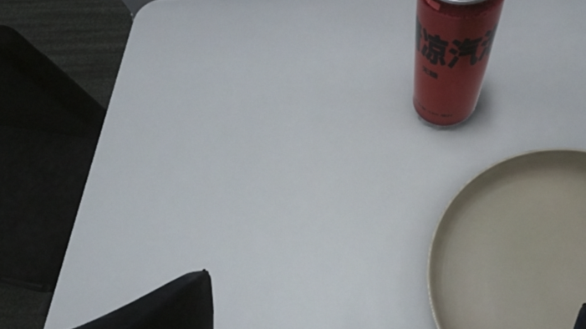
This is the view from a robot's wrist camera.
nearer the camera? point (99,34) or point (220,161)
point (220,161)
What is the range offset of point (270,103) behind point (450,270)?
approx. 11.5 cm
If I'm looking through this camera, how far away is point (274,212)?
approx. 38.9 cm
